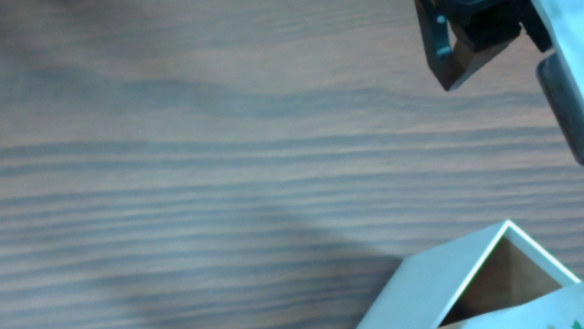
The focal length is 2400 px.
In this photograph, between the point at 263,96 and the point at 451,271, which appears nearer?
the point at 451,271

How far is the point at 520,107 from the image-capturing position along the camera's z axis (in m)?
1.148

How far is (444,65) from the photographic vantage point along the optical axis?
92.5 centimetres

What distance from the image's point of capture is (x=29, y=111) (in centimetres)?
105.1

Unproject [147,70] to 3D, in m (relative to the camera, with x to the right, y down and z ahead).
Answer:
(-0.065, -0.042, 1.076)

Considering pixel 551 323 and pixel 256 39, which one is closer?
pixel 551 323

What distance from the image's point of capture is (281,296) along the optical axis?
108.0 cm

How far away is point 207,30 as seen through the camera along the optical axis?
1092 mm

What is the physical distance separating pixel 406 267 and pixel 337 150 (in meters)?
0.063

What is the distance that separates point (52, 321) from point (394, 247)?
0.169 meters

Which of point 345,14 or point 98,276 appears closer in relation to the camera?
point 98,276

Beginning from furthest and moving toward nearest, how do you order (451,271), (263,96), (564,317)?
1. (263,96)
2. (451,271)
3. (564,317)

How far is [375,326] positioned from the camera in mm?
1064

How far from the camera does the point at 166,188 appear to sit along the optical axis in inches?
42.07

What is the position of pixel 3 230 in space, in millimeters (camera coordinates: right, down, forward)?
(-125, 29, 1035)

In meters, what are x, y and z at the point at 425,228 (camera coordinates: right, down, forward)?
(0.062, 0.030, 1.115)

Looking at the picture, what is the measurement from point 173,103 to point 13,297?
0.117 meters

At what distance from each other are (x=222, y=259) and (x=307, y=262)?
0.041m

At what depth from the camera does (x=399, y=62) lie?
1.127 meters

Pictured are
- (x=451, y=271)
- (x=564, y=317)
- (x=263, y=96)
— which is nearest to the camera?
(x=564, y=317)

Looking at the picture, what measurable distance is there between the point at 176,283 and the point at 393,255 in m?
0.108

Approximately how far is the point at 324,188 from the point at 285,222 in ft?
0.084

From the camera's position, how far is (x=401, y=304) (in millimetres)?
1055
